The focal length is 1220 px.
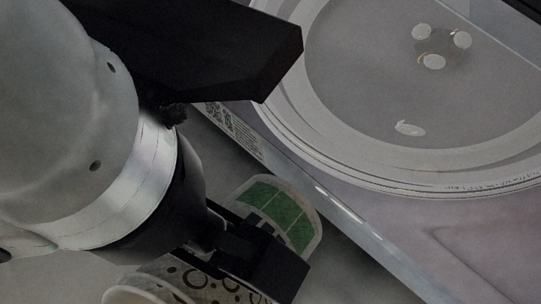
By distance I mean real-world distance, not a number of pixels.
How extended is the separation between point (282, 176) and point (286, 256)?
172 mm

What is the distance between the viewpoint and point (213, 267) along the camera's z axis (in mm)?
644

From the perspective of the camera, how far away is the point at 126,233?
0.55m

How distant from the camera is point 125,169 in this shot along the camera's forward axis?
1.689 ft

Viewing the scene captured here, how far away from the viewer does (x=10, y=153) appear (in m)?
0.45

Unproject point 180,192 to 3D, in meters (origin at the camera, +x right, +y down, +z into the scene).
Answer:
(-0.042, 0.019, 0.577)

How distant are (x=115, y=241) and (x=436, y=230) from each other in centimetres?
24.3

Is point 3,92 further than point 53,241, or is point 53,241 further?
point 53,241

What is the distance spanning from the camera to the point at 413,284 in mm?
727

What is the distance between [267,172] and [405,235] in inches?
5.35

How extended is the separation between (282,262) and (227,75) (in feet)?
0.37

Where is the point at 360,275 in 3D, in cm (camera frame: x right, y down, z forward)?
(5.7, 7.8, 77.1)

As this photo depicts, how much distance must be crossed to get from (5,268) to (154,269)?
150 millimetres

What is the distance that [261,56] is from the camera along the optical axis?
0.56 metres

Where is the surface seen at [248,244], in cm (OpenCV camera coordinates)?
(-1.1, 4.6, 60.6)

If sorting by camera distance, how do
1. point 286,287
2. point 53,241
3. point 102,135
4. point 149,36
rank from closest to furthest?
point 102,135, point 53,241, point 149,36, point 286,287

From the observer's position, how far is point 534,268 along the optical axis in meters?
0.71

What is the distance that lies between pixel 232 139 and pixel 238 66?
0.30m

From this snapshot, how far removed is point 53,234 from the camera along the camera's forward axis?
1.741 feet

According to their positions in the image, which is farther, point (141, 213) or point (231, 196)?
point (231, 196)

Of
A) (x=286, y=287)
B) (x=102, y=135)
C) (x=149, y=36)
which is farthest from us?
(x=286, y=287)

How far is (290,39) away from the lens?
1.861 ft

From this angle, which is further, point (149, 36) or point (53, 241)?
point (149, 36)
